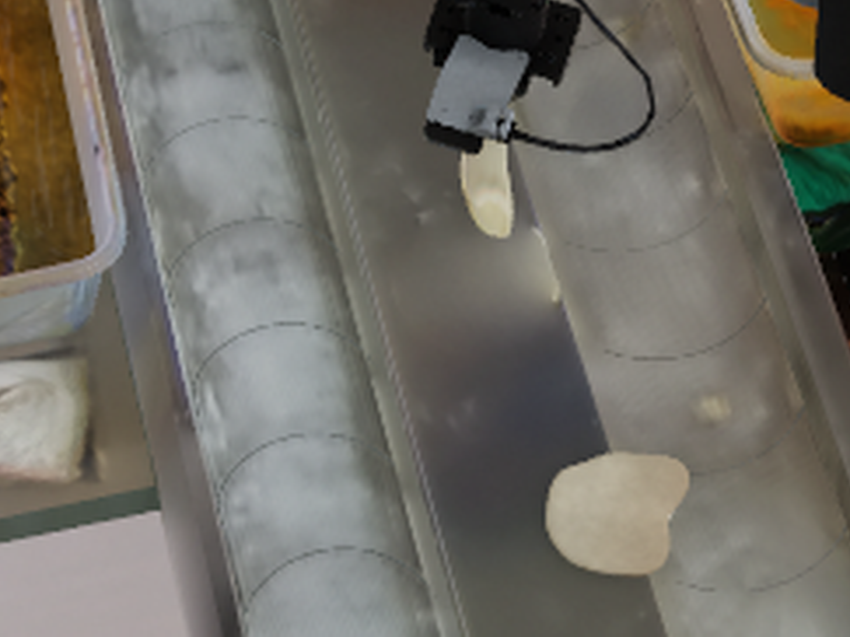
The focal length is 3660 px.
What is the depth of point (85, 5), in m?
2.947
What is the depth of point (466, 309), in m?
2.736
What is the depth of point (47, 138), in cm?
285.3
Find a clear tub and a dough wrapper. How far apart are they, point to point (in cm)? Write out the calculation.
Clear tub: pixel (64, 313), depth ≈ 277.5 cm
Dough wrapper: pixel (627, 516), depth ≈ 260.5 cm
Difference in the image plane ≈ 42.3 cm
Depth difference = 277.5 - 260.5 = 17.0 cm
Total distance = √(difference in the image plane² + depth difference²) = √(42.3² + 17.0²) = 45.6 cm
